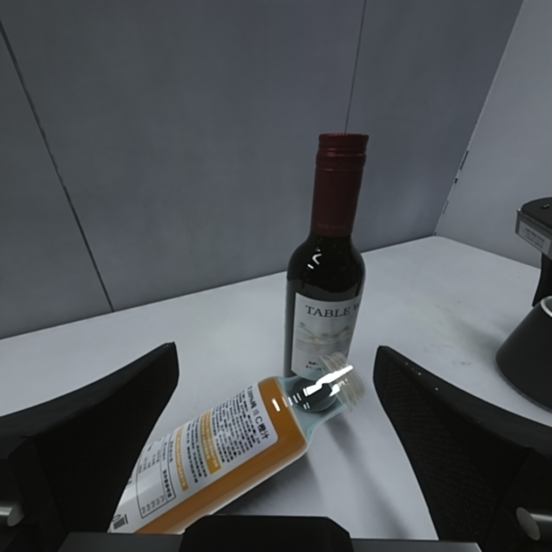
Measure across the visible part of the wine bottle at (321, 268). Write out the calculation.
Physical size ≈ 5.7 cm
Edges: (287, 267), (365, 270)
Apparent size = √((365 - 287)² + (270 - 267)²) = 78 px
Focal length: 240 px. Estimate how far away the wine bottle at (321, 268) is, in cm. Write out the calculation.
Depth = focal length · physical size / apparent size = 240 · 5.7 / 78 = 17.5 cm
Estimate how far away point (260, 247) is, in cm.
43.3
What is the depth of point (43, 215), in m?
0.277
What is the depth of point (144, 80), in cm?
26.2
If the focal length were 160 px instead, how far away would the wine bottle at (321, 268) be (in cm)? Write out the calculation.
Depth = focal length · physical size / apparent size = 160 · 5.7 / 78 = 11.7 cm
